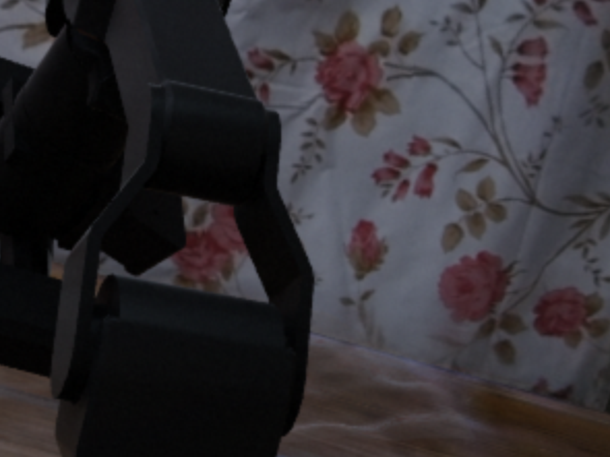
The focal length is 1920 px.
- From this vantage point, how far off is the surface at 218,156? Give it in meters.
- Maybe 0.68m.
- Looking at this photo, what's the depth of the surface at 381,21? Give it in meters.
- Its depth is about 1.63m.
- How far back is the surface at 530,253 relative to the surface at 185,32, as seen by the camera? Give it in meters.
- It's 0.92m deeper.
